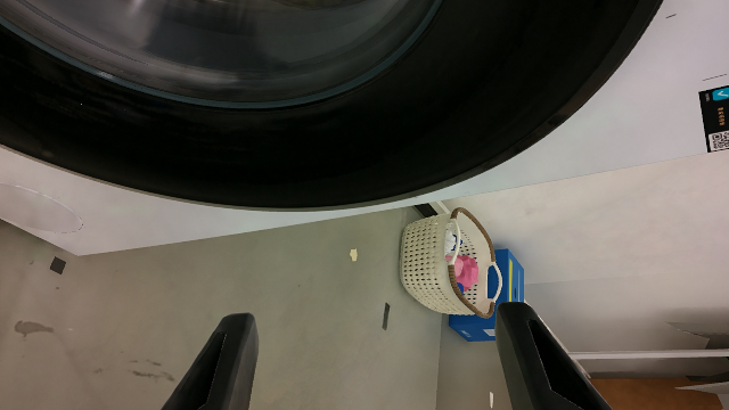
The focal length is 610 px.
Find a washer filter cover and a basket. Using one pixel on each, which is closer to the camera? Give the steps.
Washer filter cover: pixel (21, 198), depth ~ 59.4 cm
Basket: pixel (483, 261), depth ~ 168.8 cm
Comparison: 59.4 < 168.8
Closer to the camera: washer filter cover
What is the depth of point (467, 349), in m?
1.831
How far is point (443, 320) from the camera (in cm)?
170.8
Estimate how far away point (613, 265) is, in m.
1.848
